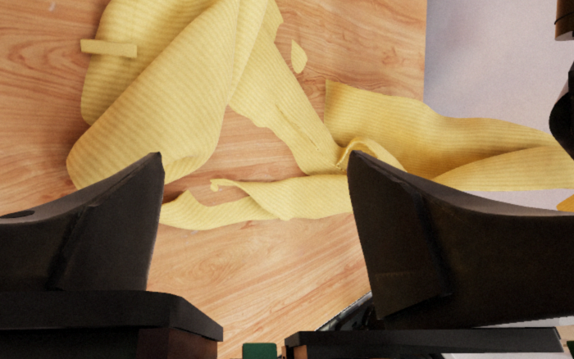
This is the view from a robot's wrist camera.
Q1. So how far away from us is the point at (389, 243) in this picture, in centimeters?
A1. 10.9

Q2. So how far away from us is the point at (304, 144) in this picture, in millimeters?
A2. 408

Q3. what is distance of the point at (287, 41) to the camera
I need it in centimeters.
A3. 39.3

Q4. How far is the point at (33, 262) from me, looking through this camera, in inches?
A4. 2.2

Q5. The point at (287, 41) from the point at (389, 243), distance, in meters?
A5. 0.346

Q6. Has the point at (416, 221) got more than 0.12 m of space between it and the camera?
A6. no

